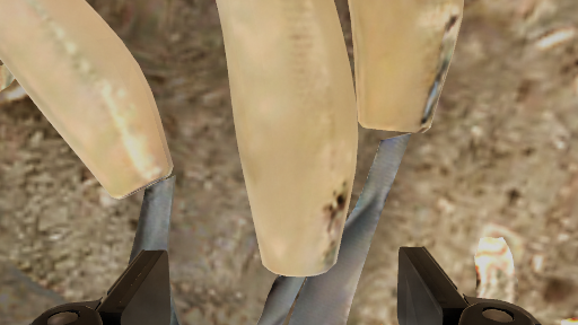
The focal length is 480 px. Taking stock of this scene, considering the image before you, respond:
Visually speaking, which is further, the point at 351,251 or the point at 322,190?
the point at 351,251

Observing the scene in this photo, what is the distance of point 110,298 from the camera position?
3.78 inches

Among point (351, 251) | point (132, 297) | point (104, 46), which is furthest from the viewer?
point (351, 251)

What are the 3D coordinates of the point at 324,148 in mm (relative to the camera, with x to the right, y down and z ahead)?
(13, -5, 170)

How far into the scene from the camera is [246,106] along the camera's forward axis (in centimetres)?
17.1

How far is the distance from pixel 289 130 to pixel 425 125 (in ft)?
0.182

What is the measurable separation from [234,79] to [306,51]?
0.030 metres

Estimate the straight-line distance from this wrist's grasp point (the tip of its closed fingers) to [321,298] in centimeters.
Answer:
8.5

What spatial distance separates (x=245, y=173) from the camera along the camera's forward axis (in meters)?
0.184

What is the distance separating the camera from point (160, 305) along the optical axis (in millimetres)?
119

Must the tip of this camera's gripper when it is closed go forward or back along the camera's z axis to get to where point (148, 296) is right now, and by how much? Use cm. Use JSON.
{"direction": "back", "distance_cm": 2.5}

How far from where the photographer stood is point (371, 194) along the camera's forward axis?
0.198 metres

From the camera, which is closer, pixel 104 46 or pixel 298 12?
pixel 298 12

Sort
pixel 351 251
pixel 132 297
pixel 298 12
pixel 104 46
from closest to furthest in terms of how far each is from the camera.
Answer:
pixel 132 297, pixel 298 12, pixel 104 46, pixel 351 251

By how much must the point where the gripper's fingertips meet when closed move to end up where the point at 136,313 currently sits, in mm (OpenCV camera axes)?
(-30, -1, -34)

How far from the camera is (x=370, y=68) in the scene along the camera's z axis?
0.593 ft

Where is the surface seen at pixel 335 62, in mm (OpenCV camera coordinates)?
(17, -36, 170)

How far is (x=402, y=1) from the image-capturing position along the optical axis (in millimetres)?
169

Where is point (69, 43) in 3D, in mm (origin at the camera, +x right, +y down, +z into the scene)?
(-81, -44, 175)

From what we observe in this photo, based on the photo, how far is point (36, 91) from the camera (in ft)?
0.587

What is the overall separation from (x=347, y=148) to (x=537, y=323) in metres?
0.097

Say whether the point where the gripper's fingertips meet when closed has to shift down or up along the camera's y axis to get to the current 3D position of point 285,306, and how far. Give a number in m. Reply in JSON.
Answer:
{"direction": "down", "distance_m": 0.030}

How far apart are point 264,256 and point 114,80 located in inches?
3.50

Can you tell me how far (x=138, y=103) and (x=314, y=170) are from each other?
74mm

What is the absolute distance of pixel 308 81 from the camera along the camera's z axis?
6.47 inches

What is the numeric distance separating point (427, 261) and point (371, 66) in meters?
0.090

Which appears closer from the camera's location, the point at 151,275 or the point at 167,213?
the point at 151,275
